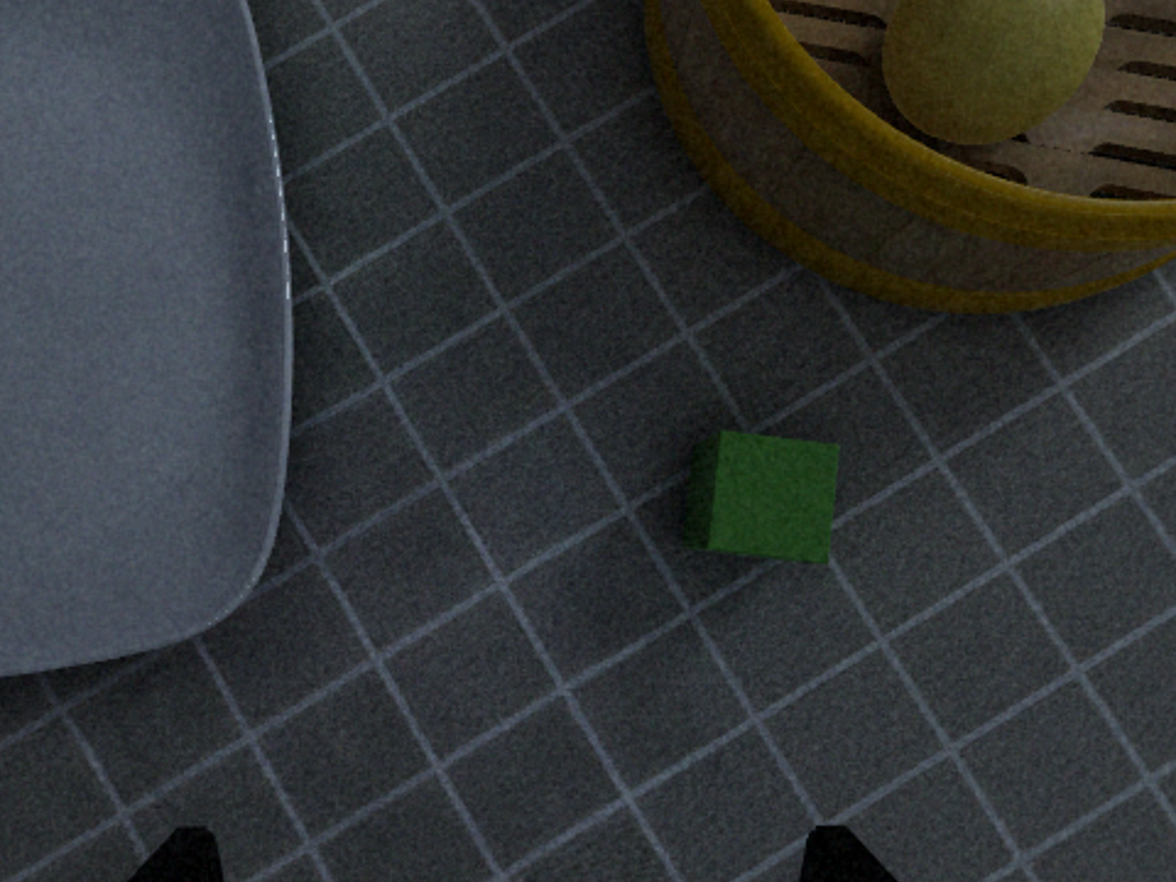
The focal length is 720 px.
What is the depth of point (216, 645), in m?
0.236
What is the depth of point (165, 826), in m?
0.232
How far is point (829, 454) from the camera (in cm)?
20.2
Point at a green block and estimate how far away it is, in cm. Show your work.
Position in the image: (790, 515)
Edge pixels: (688, 488), (832, 504)
Span in pixels = √((832 − 688)² + (504 − 488)²) = 145 px
Physical span ≈ 4.2 cm
Depth = focal length × physical span ÷ span in pixels = 720 × 4.2 ÷ 145 = 20.9 cm
